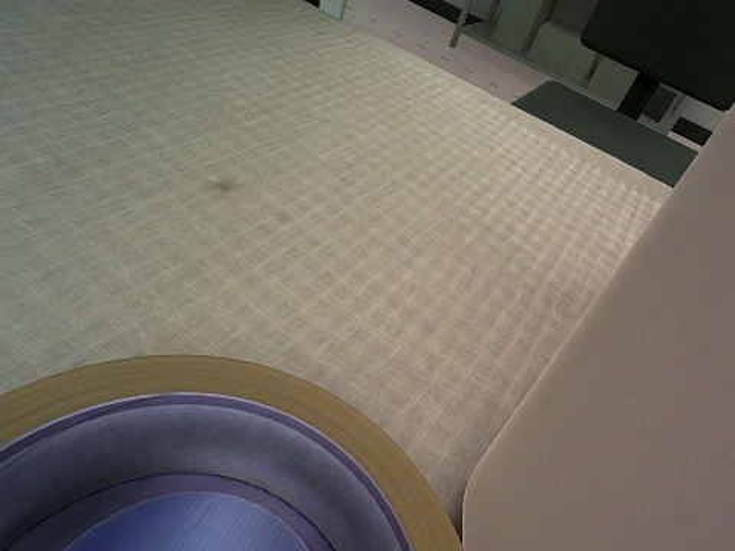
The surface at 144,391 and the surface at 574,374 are 0.08 meters apart.
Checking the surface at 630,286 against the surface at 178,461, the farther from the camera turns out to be the surface at 178,461.
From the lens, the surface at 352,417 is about 0.11 meters away.
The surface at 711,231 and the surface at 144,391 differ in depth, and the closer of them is the surface at 711,231.
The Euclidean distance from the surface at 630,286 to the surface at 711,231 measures 0.02 meters.
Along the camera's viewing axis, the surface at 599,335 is 0.09 meters out.
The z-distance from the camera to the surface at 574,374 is 0.10 meters.
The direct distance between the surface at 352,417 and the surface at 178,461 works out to 0.04 meters.
